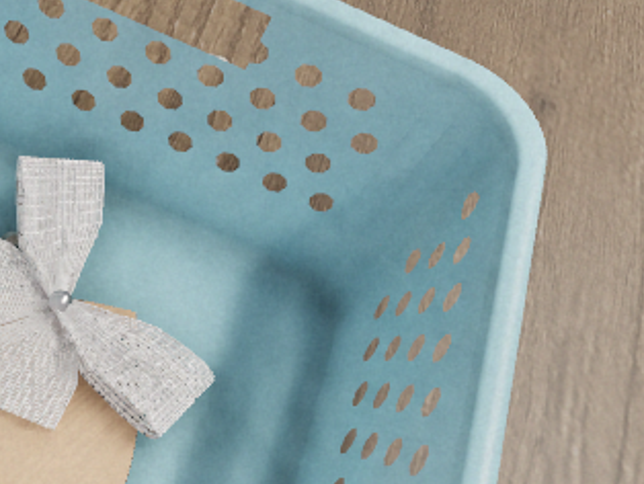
> What distance separates the white bow ornament at (1,378) from the camera (mm)?
The white bow ornament at (1,378) appears at a camera distance of 260 millimeters.
> From the viewpoint of this shot, is point (312,384) under 200 millimeters away? Reply YES or NO.
NO
> Tell me how far it is between the white bow ornament at (1,378) and point (312,384). (Unit: mm)
The estimated distance from point (312,384) to the white bow ornament at (1,378) is 86 millimeters.
> does point (433,97) exceed 530 millimeters in distance from the camera
Reply YES or NO.
NO
> How far back from the lens is point (148,284) (mm)?
The distance between the camera and point (148,284) comes out to 303 millimeters.
> How long would a straight line from point (48,89) to point (433,97) be (mm)?
The real-world distance between point (48,89) and point (433,97) is approximately 103 millimeters.
> How far off is point (634,376) from point (325,85) (mm)?
The vector from point (325,85) to point (634,376) has a length of 147 millimeters.
